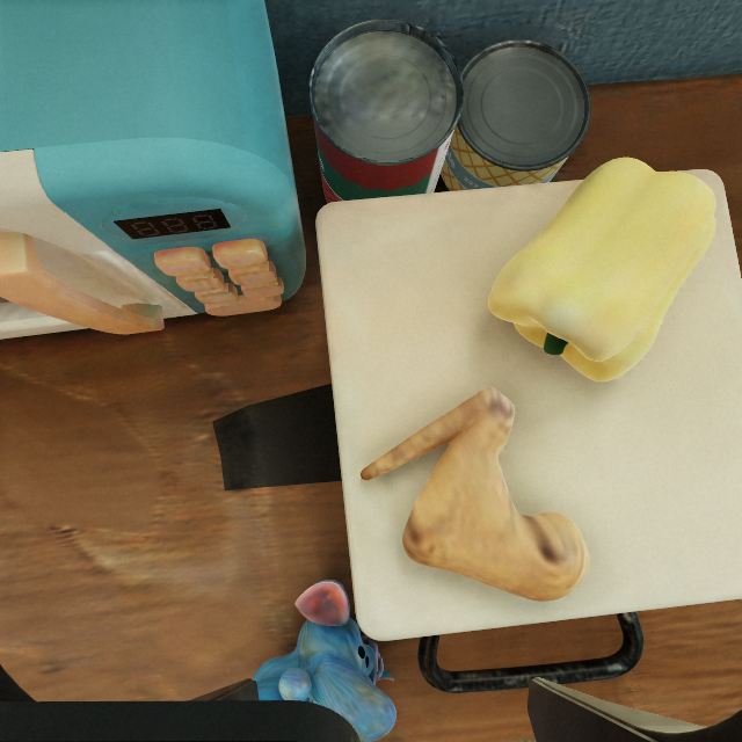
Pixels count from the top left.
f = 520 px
[request] Give the along-axis distance from the fingertip plane to the point at 593,619. Report lengths in mm.
[reply] 107
[request] how much do we shift the wrist sideways to center the fingers on the toy chicken wing
Report lengths in mm.
[reply] 36 right
[request] how to center the jaws on the cylindrical metal container near 408,97? left or right, up or down, how much
Report lengths in mm.
[reply] 7 right / 169 up
[request] Is the point at 357,72 on the gripper's right or left side?
[reply] left
[request] Horizontal and vertical move so the jaws point at the point at 725,419, in mm?
[reply] 114 right / 58 up
[request] gripper pushed 30 millimetres where it points... still short of the point at 725,419? Yes or no?
[reply] yes
[request] Based on the wrist camera, what up or down move of the end effector aligns it with the toy chicken wing, in mm?
[reply] 34 up
